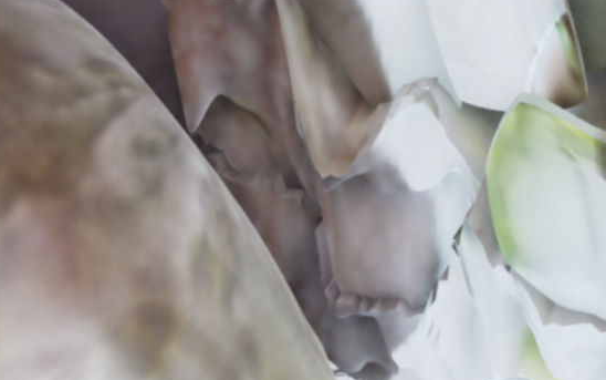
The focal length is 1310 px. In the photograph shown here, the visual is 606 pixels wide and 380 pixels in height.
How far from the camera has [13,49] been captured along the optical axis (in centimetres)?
17.2

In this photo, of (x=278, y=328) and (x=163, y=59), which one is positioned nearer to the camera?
(x=278, y=328)

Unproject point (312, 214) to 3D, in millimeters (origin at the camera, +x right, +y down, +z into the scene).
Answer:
(2, 4, 225)

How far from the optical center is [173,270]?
167mm

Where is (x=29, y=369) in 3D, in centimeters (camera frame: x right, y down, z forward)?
(-3.2, 2.1, 15.4)

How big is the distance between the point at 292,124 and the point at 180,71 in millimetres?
24

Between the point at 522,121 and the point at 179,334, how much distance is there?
0.050 meters

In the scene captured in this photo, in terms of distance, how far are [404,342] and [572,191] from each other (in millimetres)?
52

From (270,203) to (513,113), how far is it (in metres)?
0.078

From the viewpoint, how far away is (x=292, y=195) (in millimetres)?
230

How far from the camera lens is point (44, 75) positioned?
0.564ft

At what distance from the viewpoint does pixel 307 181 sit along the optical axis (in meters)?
0.222

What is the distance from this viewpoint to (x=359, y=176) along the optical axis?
20.6 cm

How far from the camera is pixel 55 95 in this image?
0.559ft

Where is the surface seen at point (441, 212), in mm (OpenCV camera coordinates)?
(22, 3, 204)

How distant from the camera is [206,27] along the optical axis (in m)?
0.222

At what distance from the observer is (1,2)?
180 mm

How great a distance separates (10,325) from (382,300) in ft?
0.232
